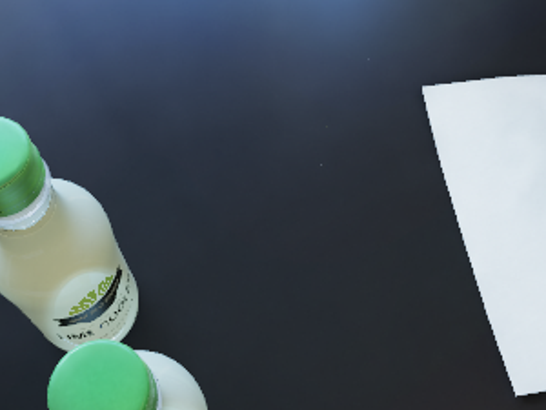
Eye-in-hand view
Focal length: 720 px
The vector from the green capped bottle at (44, 276) to point (186, 44) has a length of 20.7 cm.
The camera sees the green capped bottle at (44, 276) at a depth of 24.2 cm.
The Euclidean distance from point (40, 28) to point (488, 317) measures 29.3 cm.
The scene depth at point (488, 317) is 35.4 cm.
